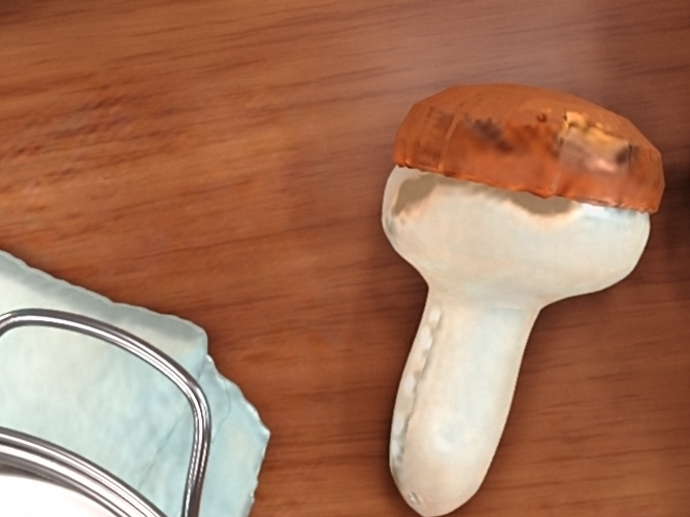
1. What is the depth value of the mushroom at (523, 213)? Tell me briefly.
201 millimetres from the camera.
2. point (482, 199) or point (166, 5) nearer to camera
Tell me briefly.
Point (482, 199) is in front.
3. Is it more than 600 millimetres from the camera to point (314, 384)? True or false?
False
